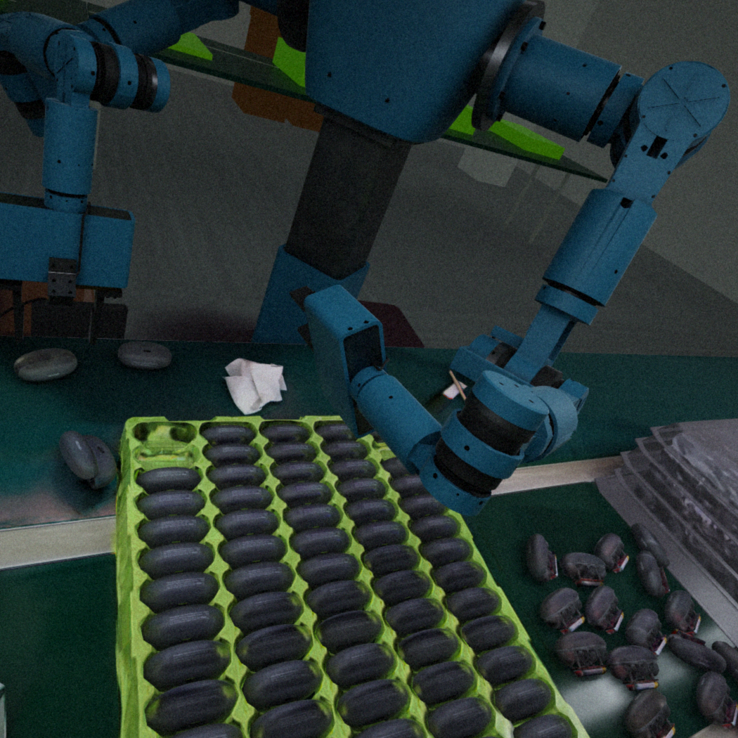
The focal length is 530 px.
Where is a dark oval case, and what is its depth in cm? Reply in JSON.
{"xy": [346, 676], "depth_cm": 46.1}
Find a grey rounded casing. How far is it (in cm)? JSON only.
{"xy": [587, 562], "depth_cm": 66.8}
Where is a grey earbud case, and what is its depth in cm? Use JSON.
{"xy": [38, 372], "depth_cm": 63.6}
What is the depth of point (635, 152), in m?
0.622
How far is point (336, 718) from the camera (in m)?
0.436
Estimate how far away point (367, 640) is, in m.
0.502
